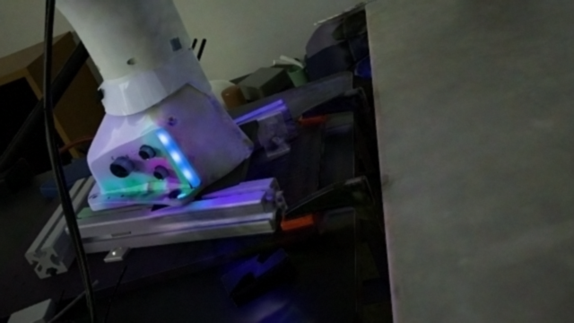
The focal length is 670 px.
depth to the spot at pixel (329, 317) (centimetres) = 58
viewer distance to the spot at pixel (573, 87) (centimetres) = 72
the spot at pixel (263, 54) distance from lens (centimetres) = 225
spatial distance the spot at pixel (573, 87) to the spot at pixel (329, 317) (centimetres) = 37
dist the spot at pixel (30, 182) to the spot at pixel (310, 210) (centimetres) = 71
the spot at pixel (263, 54) to the spot at pixel (294, 303) straight line (centimetres) = 171
the spot at pixel (102, 96) depth estimate (centimetres) = 78
